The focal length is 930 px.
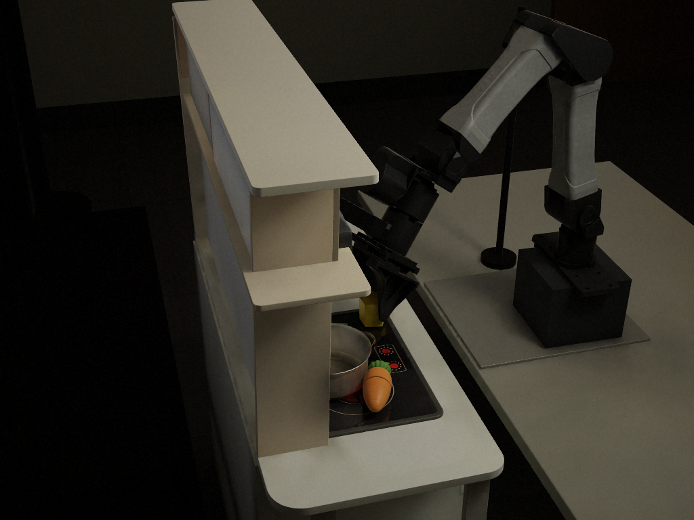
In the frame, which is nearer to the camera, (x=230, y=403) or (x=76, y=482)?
(x=230, y=403)

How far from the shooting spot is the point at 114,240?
2793mm

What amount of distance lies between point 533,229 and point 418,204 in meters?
0.683

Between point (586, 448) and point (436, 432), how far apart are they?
0.288 m

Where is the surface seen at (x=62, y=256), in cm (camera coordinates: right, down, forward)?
(-82.8, -0.9, 270.2)

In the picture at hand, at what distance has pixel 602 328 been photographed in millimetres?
1564

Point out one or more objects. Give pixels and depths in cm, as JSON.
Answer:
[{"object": "toy carrot", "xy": [379, 386], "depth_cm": 121.1}]

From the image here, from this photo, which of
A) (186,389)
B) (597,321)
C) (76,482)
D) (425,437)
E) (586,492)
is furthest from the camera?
(186,389)

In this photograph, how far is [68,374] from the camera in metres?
2.210

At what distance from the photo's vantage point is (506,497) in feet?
6.114

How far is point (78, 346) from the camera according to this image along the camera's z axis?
2.310 meters

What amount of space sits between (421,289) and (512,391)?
336mm

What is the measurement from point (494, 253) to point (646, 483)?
0.642 metres

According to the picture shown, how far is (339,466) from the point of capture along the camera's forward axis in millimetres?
1134

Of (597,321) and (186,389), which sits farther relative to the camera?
(186,389)

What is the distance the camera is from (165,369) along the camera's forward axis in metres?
2.227

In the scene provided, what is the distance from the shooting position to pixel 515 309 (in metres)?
1.662

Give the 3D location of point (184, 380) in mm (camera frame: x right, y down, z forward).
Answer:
(-386, 285, 2200)
